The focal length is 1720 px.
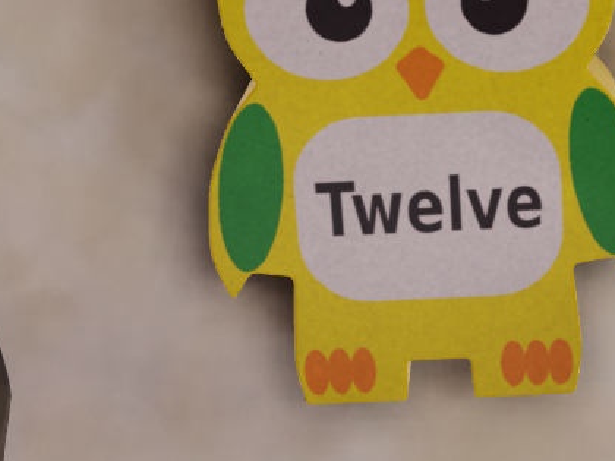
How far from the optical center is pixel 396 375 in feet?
0.724

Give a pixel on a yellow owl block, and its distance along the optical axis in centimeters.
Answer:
[478,12], 20.4 centimeters

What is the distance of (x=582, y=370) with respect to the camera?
238 mm

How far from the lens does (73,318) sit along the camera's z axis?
0.242m

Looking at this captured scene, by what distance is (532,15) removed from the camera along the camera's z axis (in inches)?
8.03

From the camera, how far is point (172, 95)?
23.1 centimetres

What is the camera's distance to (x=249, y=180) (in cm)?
21.4

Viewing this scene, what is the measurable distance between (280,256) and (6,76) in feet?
0.150

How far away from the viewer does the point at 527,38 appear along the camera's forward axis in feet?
0.672

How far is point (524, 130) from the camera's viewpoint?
0.684ft

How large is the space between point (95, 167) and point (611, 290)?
0.072 m

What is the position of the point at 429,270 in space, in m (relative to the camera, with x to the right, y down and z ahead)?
(0.015, 0.005, 0.216)

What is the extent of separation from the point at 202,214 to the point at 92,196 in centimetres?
1.5

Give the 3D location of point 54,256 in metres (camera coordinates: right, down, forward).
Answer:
(-0.034, 0.004, 0.240)

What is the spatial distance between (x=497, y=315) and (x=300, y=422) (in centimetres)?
4.1
